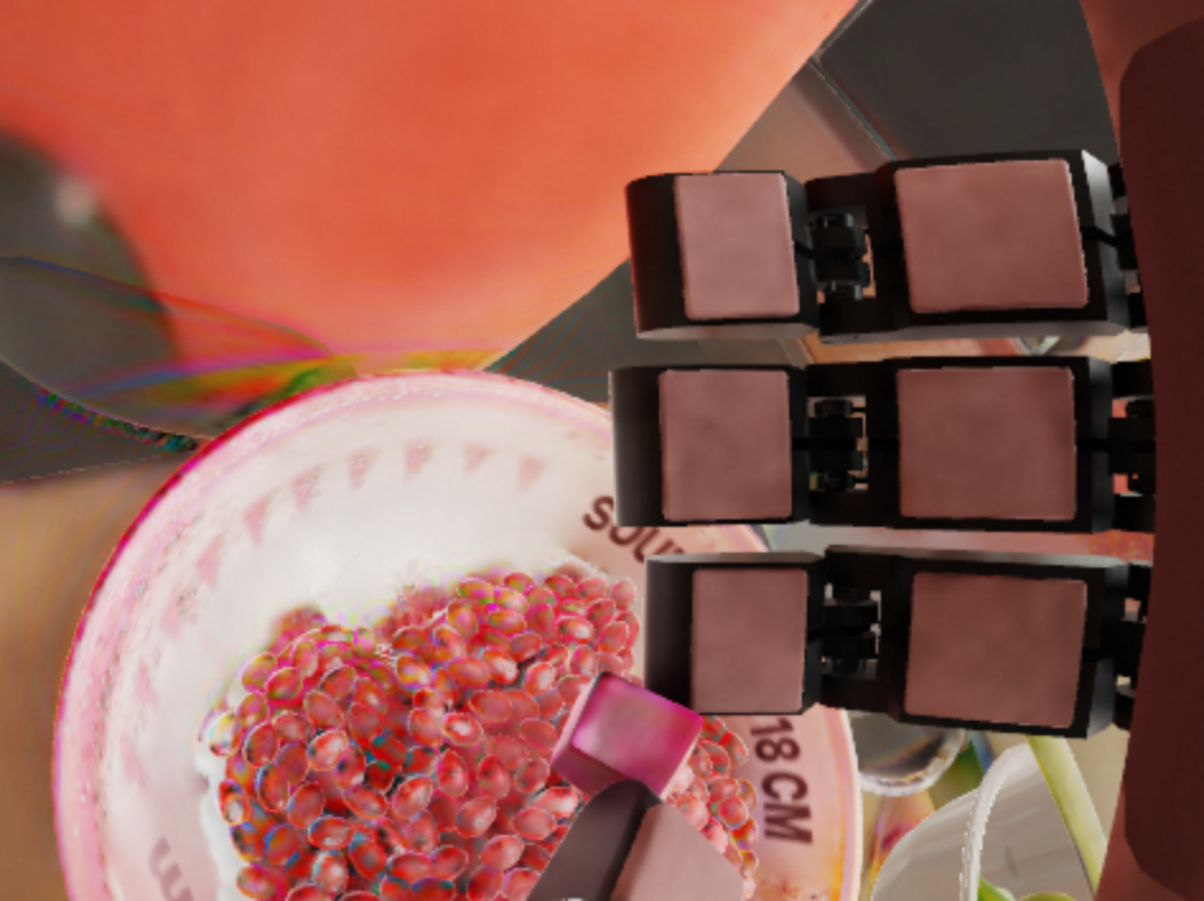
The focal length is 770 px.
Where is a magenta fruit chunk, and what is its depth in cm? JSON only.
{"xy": [655, 749], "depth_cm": 11.6}
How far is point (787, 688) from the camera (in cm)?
12.0
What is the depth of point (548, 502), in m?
0.20
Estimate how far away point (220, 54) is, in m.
0.09
